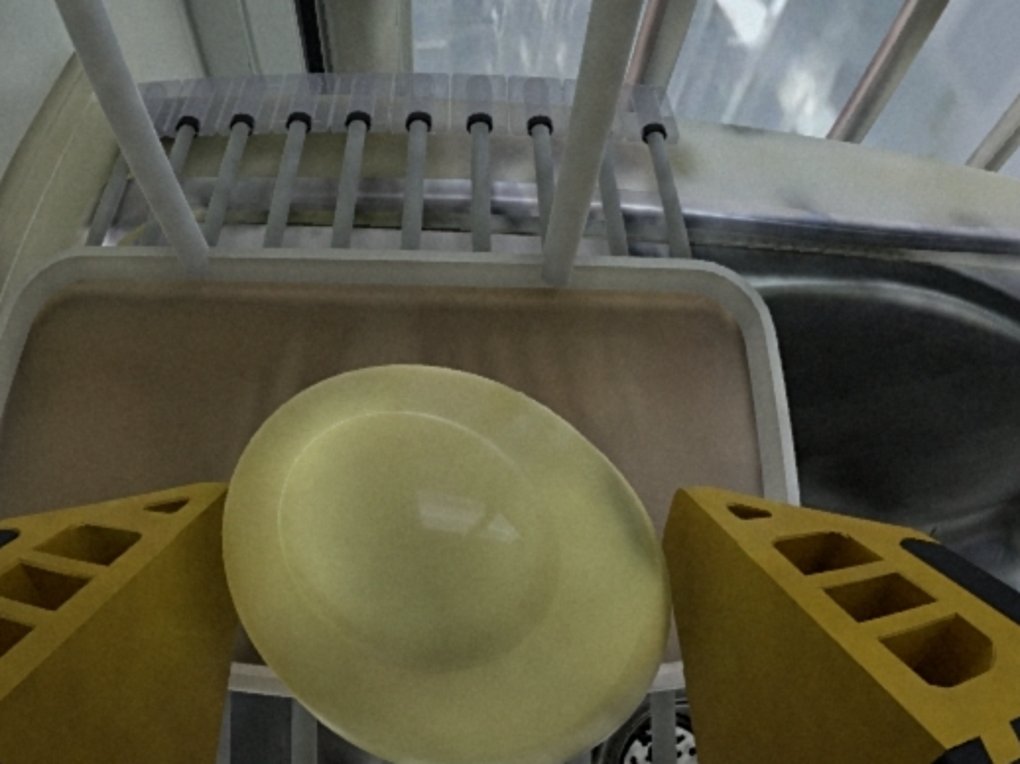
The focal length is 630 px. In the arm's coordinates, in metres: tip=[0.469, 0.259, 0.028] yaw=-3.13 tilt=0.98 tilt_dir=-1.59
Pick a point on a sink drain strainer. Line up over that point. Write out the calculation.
Sink drain strainer: at (629, 731)
Spot straight below the gripper: (448, 549)
Gap right in the image ≈ 0.103 m
Gap up in the image ≈ -0.080 m
Image right, in the arm's axes = (cos(yaw), sin(yaw)) = (cos(-3.13), sin(-3.13)) = (-1.000, -0.012)
Image up, in the arm's axes = (-sin(yaw), cos(yaw)) = (0.012, -1.000)
Move = gap right * image right + gap up * image up = 0.103 * (-1.000, -0.012) + (-0.080) * (0.012, -1.000) = (-0.104, 0.079) m
Target = tip + move = (0.469, 0.259) + (-0.104, 0.079) = (0.365, 0.338) m
Distance to move = sqrt((-0.104)^2 + 0.079^2) = 0.131 m
Lined up before the move (within 0.02 m)? 0.131 >= 0.02, so no
